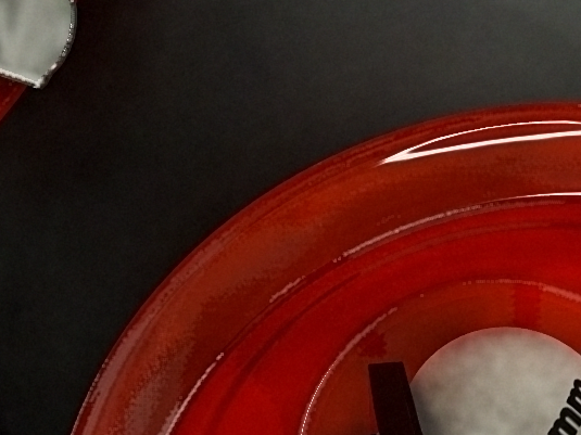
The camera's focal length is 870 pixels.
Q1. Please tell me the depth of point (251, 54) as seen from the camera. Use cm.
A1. 18.2 centimeters

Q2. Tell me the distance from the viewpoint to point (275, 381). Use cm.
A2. 17.7 centimeters

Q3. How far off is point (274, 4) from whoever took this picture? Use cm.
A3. 17.9 centimeters

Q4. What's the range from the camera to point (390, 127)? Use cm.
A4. 18.4 centimeters

